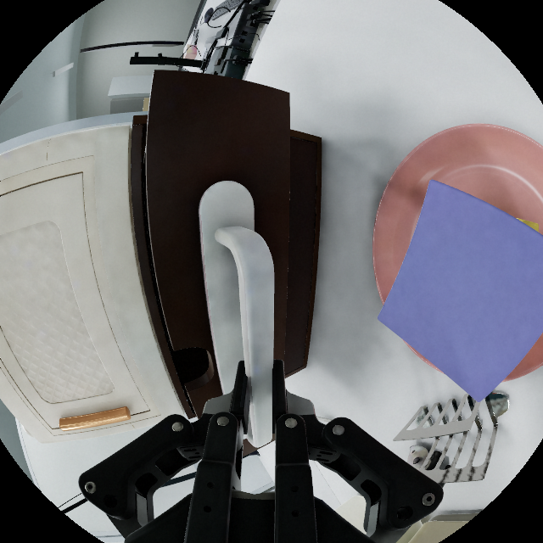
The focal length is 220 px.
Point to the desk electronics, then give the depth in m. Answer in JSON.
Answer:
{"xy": [232, 58], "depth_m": 0.343}

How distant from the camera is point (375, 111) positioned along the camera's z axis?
16.3 cm

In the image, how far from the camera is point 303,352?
1.076 feet

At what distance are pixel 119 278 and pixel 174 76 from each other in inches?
6.15

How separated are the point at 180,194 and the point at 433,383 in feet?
0.879

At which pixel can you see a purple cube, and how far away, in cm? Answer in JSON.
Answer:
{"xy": [495, 292], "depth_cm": 4.1}

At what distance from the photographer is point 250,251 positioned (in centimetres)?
8.4

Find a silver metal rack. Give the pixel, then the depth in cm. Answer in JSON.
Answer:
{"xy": [452, 428], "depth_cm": 9.7}

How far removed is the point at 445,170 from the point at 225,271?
0.182 meters

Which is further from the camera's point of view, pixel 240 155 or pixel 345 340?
pixel 345 340

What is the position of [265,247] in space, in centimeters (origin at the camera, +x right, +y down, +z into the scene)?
(-0.3, -1.0, 8.8)

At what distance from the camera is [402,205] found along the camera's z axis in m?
0.163

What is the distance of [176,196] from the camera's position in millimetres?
89

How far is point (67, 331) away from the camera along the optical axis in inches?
5.32

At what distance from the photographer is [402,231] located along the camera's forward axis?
172 mm

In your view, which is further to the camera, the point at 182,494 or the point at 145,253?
the point at 182,494

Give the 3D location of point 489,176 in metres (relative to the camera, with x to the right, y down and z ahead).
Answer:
(0.163, -0.071, 0.094)

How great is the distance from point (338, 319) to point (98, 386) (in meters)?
0.300

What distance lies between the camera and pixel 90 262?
5.44 inches

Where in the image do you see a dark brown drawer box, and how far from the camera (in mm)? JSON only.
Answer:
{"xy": [231, 177], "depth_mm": 101}

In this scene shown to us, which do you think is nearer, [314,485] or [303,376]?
[303,376]
